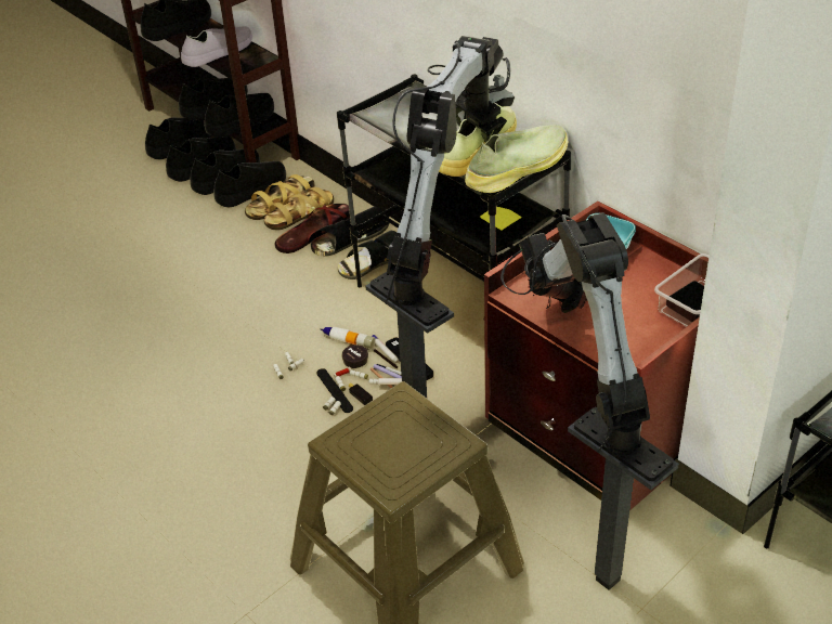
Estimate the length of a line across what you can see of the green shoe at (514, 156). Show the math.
Physical size ≈ 11.2 cm
Edges: (504, 133), (524, 176)
Apparent size = sqrt((524 - 504)^2 + (176 - 133)^2) = 47 px
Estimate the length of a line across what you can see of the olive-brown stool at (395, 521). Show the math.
Physical size ≈ 38.8 cm
Edges: (346, 417), (430, 592)
Apparent size = sqrt((430 - 346)^2 + (592 - 417)^2) = 194 px
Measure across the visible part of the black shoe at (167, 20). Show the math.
Physical size ≈ 22.5 cm
Edges: (140, 20), (209, 20)
Apparent size = 209 - 140 = 69 px
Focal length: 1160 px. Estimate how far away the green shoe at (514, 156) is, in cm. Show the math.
Depth = focal length * physical size / apparent size = 1160 * 11.2 / 47 = 276.4 cm
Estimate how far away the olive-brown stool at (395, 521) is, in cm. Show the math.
Depth = focal length * physical size / apparent size = 1160 * 38.8 / 194 = 232.0 cm
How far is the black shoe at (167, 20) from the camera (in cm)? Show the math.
Depth = focal length * physical size / apparent size = 1160 * 22.5 / 69 = 378.3 cm
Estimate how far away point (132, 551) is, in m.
2.64
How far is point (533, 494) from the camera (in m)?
2.71
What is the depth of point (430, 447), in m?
2.31
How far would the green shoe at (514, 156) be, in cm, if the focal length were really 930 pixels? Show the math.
Depth = focal length * physical size / apparent size = 930 * 11.2 / 47 = 221.6 cm
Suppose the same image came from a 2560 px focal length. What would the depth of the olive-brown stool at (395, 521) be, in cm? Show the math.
Depth = focal length * physical size / apparent size = 2560 * 38.8 / 194 = 512.0 cm
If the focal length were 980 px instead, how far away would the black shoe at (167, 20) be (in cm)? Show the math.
Depth = focal length * physical size / apparent size = 980 * 22.5 / 69 = 319.6 cm
